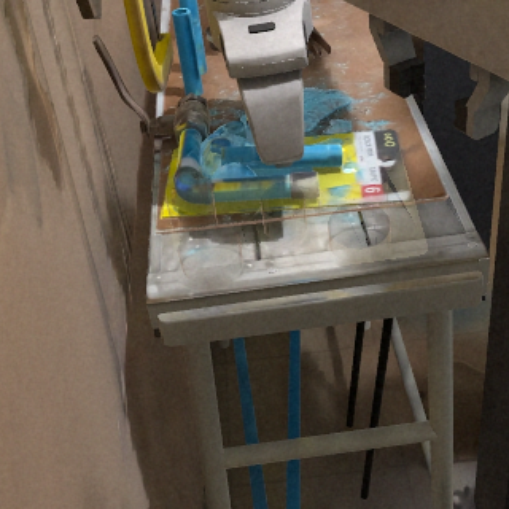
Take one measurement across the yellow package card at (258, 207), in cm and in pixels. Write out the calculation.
True span ≈ 22.4 cm
Edge pixels: (153, 221), (410, 187)
Span in the image = √((410 − 153)² + (221 − 187)²) = 259 px
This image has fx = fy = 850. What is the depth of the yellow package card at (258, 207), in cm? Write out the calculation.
Depth = focal length × true span / span in the image = 850 × 22.4 / 259 = 73.5 cm
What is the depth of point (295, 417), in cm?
133.5
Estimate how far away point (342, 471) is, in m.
1.452
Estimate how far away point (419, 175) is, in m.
0.806
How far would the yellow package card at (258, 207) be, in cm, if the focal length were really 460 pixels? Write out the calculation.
Depth = focal length × true span / span in the image = 460 × 22.4 / 259 = 39.8 cm
